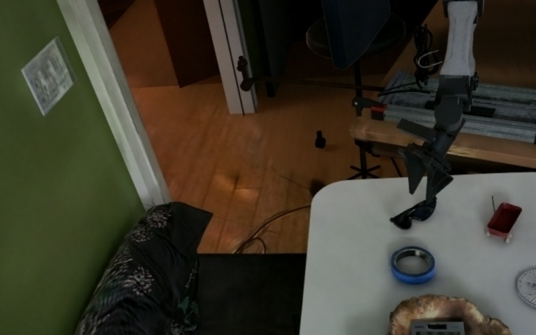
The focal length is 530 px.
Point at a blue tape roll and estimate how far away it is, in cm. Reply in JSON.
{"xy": [427, 273], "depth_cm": 116.4}
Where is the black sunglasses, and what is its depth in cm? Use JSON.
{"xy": [404, 223], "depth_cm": 132.3}
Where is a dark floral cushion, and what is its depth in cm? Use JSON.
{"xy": [149, 299], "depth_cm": 133.1}
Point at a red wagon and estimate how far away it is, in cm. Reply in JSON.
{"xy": [511, 216], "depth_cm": 125.8}
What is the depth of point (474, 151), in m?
1.498
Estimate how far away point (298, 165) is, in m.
2.820
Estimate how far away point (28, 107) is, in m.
1.206
